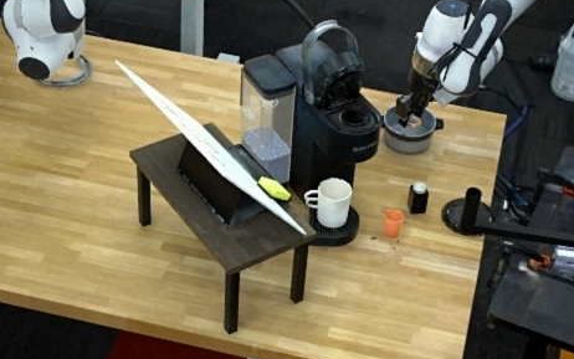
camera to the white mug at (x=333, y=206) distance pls 2.51 metres
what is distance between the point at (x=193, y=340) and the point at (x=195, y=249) 0.24 metres
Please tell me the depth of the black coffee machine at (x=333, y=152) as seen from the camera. 2.45 metres
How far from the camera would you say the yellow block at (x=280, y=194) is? 2.32 metres
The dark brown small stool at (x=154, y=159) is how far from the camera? 2.43 metres
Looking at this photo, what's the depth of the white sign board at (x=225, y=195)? 2.29 metres
